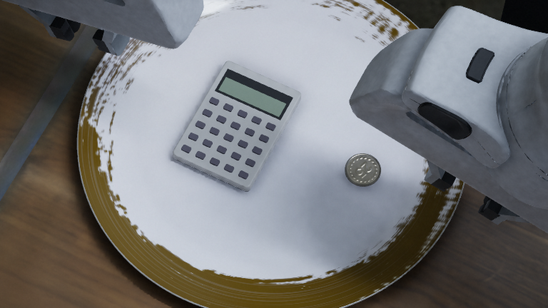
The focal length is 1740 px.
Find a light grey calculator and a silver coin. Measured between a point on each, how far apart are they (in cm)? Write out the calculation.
Light grey calculator: pixel (233, 143), depth ≈ 116.5 cm
Silver coin: pixel (362, 171), depth ≈ 116.4 cm
Gap across the image ≈ 8.8 cm
Depth gap = 116.5 - 116.4 = 0.1 cm
Total distance = sqrt(gap across the image^2 + depth gap^2) = sqrt(8.8^2 + 0.1^2) = 8.8 cm
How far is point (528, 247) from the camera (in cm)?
114.7
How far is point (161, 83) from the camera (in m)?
1.20
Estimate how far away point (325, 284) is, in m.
1.12
